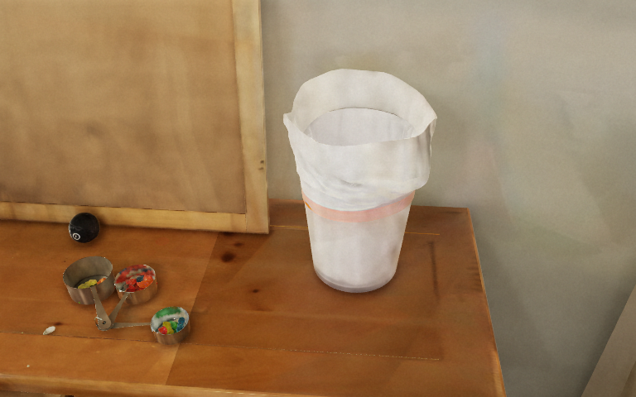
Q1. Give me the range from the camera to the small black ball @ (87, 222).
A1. 1141 millimeters

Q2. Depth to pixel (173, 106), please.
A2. 1060 millimeters

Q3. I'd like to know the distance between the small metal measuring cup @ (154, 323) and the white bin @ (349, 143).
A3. 453 millimeters

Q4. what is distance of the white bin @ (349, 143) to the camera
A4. 1053 millimeters

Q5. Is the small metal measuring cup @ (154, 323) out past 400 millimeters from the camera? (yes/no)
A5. Yes

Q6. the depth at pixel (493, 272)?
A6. 1376 millimeters

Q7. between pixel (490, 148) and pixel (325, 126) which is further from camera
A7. Pixel (490, 148)

